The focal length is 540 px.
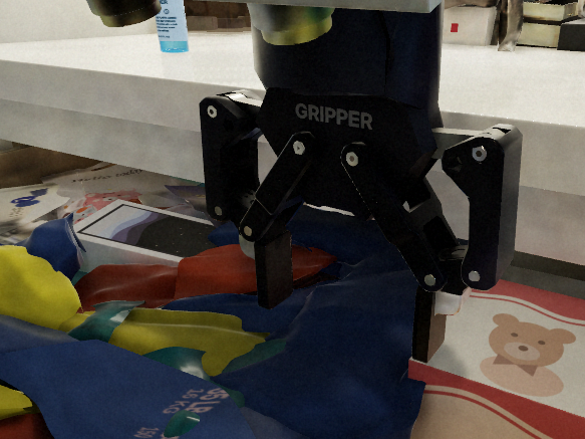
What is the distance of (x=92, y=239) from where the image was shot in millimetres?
462

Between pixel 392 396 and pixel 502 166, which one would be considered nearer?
pixel 502 166

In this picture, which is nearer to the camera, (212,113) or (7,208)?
(212,113)

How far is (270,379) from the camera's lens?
0.293 m

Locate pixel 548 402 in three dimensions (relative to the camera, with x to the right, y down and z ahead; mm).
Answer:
(128, 92, 250)

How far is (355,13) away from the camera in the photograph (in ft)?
0.602

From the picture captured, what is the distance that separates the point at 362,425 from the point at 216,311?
12.6 centimetres

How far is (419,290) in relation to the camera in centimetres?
22.0

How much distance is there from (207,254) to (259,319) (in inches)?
4.11

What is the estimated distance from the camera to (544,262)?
1.491 feet

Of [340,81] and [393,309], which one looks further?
[393,309]

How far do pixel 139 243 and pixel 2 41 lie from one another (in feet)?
1.373

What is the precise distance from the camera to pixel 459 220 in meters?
0.378

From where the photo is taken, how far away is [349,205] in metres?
0.229

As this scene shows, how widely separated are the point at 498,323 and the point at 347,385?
0.102 m

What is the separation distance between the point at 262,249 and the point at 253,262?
0.161 m

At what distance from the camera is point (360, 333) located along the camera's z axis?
1.073 feet

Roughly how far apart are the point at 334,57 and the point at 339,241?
10.79 inches

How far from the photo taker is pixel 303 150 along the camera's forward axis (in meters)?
0.225

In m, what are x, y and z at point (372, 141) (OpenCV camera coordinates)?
(0.032, -0.030, 0.211)

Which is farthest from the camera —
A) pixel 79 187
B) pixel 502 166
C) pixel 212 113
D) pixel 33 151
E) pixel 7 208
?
pixel 33 151

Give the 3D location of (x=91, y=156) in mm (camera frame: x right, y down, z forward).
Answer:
(-203, -63, 607)

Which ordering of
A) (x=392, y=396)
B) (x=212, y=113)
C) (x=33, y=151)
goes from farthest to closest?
(x=33, y=151)
(x=392, y=396)
(x=212, y=113)
